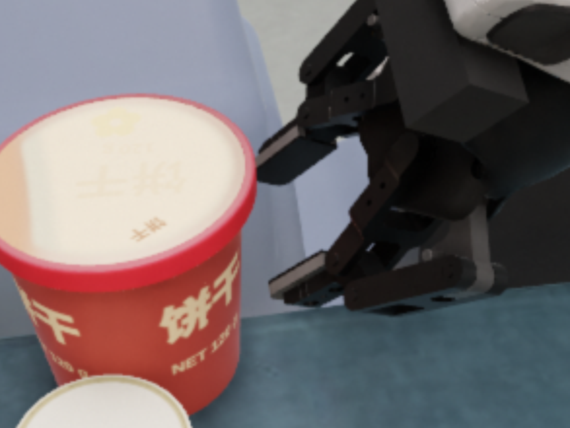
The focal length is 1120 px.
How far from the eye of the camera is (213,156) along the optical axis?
468mm

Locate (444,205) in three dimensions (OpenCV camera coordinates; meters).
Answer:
(0.056, -0.003, 0.417)

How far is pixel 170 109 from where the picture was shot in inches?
19.54

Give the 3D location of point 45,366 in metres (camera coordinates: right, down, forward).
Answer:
(-0.115, 0.074, 0.532)

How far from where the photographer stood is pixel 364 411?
1.656 feet

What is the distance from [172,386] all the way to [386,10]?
0.204 metres

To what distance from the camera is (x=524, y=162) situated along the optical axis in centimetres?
39.7

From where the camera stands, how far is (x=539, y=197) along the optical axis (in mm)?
670

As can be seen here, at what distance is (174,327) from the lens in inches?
18.07

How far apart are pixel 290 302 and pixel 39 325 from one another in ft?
0.354

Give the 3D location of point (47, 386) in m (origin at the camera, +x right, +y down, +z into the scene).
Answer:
(-0.112, 0.082, 0.522)

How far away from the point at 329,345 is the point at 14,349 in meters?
0.154

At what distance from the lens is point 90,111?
499mm

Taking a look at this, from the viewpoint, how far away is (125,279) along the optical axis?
42.2 centimetres

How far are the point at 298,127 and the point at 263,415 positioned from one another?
12.9 centimetres

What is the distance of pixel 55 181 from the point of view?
46.1 cm
